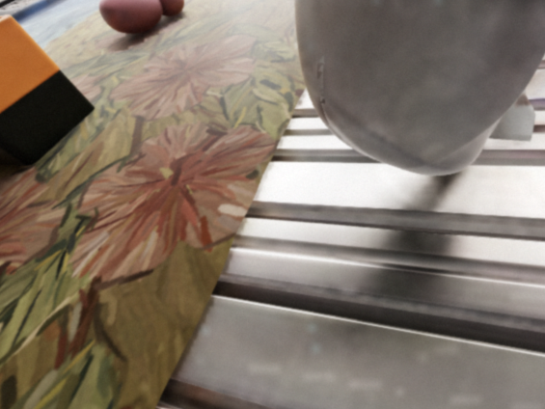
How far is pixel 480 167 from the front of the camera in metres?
0.10

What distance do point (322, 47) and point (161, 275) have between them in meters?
0.11

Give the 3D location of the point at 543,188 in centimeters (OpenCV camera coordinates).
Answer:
(11.2, -0.6, 8.8)

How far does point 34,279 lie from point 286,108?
0.538ft

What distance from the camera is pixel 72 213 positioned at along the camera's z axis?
0.17 meters

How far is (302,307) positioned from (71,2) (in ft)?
2.74

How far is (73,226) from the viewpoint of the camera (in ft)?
0.52

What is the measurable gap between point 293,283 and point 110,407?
74mm

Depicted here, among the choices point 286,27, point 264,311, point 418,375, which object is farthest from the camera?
point 286,27

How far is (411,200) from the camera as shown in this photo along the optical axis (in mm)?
104

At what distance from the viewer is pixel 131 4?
0.34 metres

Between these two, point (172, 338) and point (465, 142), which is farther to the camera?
point (172, 338)

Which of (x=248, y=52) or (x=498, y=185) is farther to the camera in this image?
(x=248, y=52)

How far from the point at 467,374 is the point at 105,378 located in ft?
0.40

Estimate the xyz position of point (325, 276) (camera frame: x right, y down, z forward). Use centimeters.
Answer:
(2.2, 2.9, 9.4)

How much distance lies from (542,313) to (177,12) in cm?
46.6

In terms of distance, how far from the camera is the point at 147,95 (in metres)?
0.25

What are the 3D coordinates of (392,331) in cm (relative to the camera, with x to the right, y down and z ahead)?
(4.1, 4.3, 7.4)

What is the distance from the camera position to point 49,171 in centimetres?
20.7

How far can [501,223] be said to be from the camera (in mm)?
88

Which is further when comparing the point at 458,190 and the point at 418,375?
the point at 458,190

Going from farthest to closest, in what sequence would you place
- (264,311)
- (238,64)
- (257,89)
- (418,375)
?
(238,64) > (257,89) > (264,311) > (418,375)

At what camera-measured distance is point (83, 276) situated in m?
0.13
